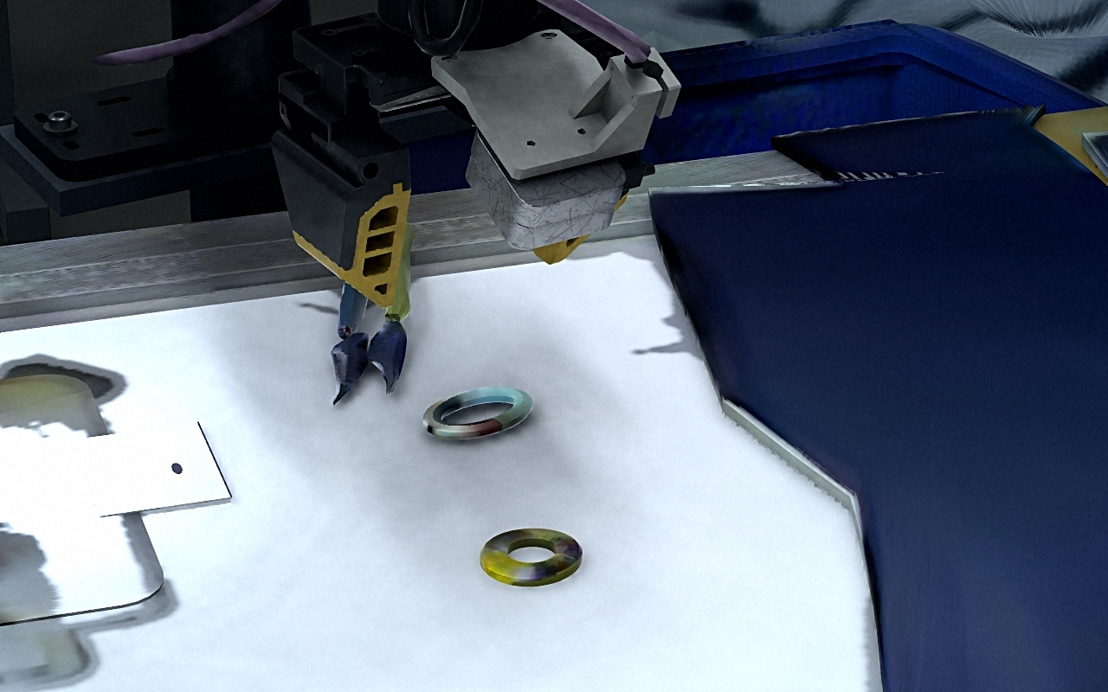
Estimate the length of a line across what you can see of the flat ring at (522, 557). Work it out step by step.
Physical size ≈ 3.6 cm
Edges: (479, 557), (582, 557)
Apparent size = 582 - 479 = 103 px
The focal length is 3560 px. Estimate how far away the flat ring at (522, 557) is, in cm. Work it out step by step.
Distance from the camera = focal length · physical size / apparent size = 3560 · 3.6 / 103 = 124.4 cm
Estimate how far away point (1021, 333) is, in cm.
138.9
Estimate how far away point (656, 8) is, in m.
2.490
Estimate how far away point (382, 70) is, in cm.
124.5
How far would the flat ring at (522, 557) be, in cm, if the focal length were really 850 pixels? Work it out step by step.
Distance from the camera = focal length · physical size / apparent size = 850 · 3.6 / 103 = 29.7 cm
